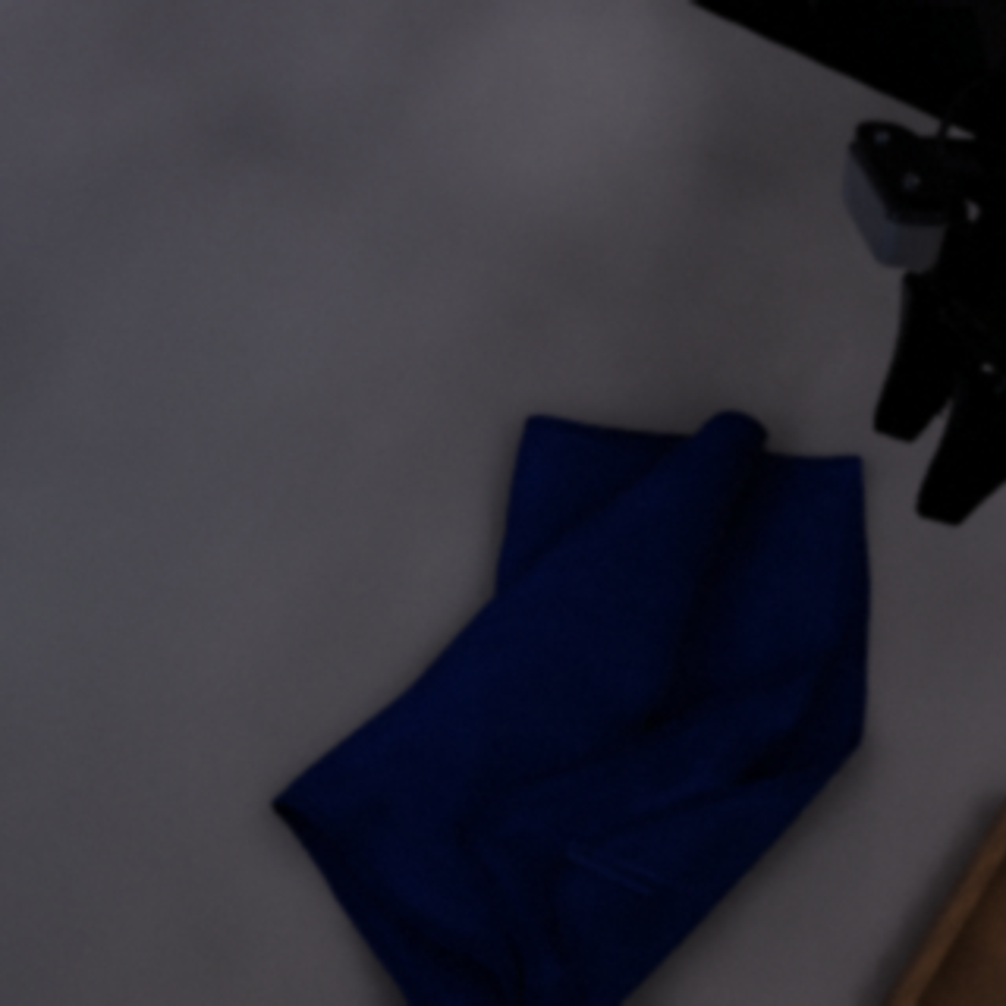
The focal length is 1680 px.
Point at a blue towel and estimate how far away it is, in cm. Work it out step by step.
Pixel: (605, 743)
Edge pixels: (471, 622), (785, 830)
Apparent span = √((785 - 471)² + (830 - 622)²) = 377 px
Real span ≈ 16.6 cm
Distance = focal length × real span / apparent span = 1680 × 16.6 / 377 = 74.0 cm
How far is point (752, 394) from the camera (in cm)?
83.0
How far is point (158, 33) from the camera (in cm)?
85.7
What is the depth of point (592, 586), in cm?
75.0
